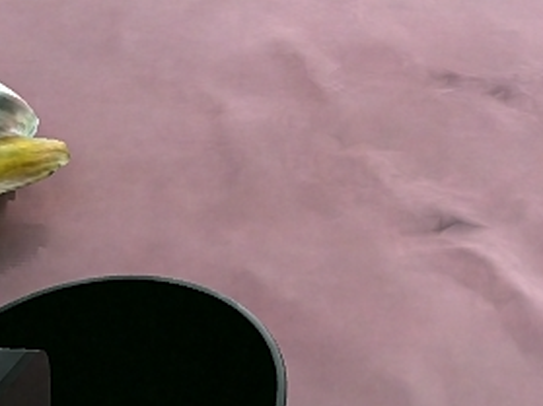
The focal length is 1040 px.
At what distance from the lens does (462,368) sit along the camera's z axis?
0.315 meters

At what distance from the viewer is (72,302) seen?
24.9cm

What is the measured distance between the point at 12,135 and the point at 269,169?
98 millimetres

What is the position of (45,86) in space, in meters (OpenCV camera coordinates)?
(-0.102, -0.053, 0.477)

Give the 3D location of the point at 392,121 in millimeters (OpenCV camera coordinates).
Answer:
(51, -34, 437)

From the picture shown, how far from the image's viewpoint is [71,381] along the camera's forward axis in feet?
0.848

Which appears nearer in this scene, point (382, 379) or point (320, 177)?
point (382, 379)

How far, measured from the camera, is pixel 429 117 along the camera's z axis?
43.9 cm

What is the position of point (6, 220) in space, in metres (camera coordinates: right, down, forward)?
(-0.097, 0.006, 0.391)

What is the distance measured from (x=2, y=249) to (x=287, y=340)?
0.370 feet

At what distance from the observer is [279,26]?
0.518 meters

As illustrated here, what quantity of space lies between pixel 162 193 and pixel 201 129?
48 mm

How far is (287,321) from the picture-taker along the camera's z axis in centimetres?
33.6

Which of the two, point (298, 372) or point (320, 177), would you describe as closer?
point (298, 372)

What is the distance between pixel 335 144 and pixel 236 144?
40mm

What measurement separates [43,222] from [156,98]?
0.098m

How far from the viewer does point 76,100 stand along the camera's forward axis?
0.465 m

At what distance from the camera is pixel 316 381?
1.034ft

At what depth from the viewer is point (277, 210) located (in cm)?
39.0

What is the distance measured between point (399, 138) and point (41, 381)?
0.979ft
